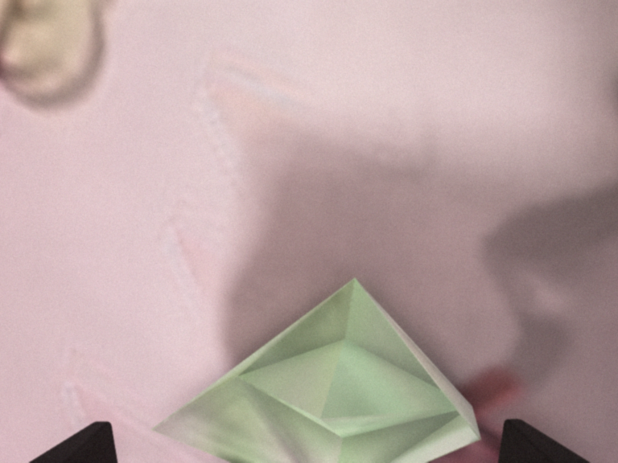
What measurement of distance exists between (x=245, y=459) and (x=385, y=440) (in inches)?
1.27

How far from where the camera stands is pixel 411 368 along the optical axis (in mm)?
129

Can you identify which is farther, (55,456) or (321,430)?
(321,430)

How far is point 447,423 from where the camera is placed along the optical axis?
0.127 m

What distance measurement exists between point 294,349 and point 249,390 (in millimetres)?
16

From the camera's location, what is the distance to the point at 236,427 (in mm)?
128

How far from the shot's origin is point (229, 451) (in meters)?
0.121

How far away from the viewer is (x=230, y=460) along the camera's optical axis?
0.120 meters

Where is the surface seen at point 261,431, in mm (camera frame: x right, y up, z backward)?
(-11, -47, -134)

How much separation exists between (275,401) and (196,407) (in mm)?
23

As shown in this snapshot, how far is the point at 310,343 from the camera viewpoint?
0.136 m

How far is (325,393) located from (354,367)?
12 mm

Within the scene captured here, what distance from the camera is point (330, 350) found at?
132mm

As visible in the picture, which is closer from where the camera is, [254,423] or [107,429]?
[107,429]

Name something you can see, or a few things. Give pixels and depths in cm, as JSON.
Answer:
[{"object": "green paper boat", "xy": [323, 392], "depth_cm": 11.7}]

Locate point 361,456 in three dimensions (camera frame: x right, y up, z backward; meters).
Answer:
(0.012, -0.052, -0.133)

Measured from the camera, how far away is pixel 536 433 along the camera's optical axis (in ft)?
0.314

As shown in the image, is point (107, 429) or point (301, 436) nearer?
point (107, 429)
